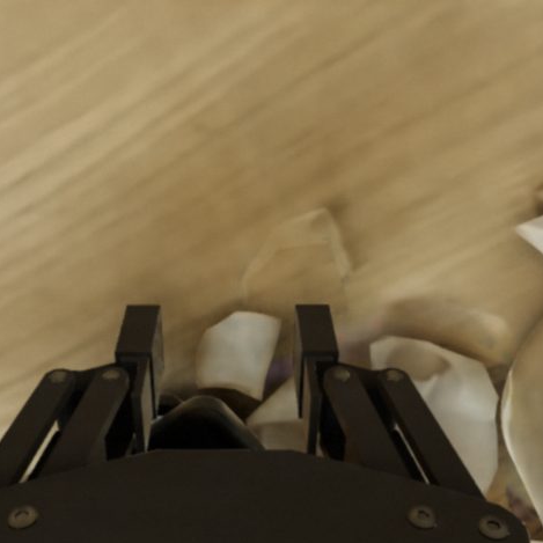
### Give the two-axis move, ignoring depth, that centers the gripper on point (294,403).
Go 0.7 in to the right and 1.0 in down.

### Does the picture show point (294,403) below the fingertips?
Yes.

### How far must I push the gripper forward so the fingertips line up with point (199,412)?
0.2 in or so.

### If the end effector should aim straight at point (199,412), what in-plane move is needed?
Just 0.3 in to the left and 1.0 in down.

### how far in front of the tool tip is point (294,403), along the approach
Still 0.4 in.

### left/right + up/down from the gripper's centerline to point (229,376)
0.0 in to the right and 0.7 in down, then it's aligned.

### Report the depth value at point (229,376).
The camera is 7.5 in from point (229,376).

